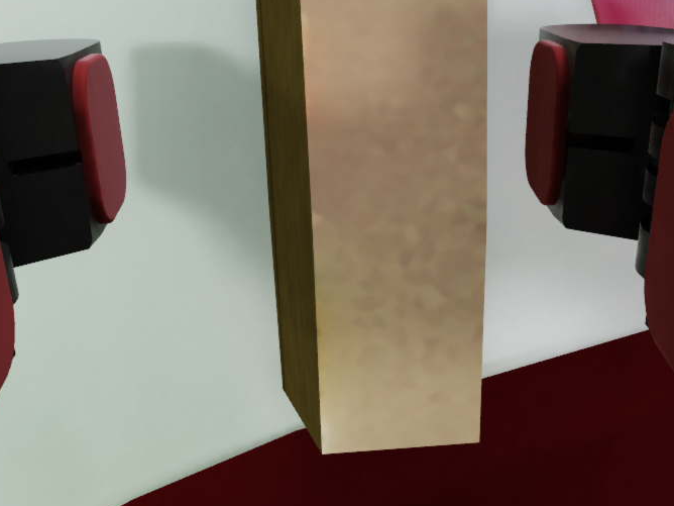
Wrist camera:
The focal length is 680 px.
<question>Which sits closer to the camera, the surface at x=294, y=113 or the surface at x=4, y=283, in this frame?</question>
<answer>The surface at x=4, y=283</answer>
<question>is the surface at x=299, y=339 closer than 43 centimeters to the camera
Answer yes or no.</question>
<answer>Yes</answer>
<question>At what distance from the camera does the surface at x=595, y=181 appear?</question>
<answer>13.3 centimeters</answer>
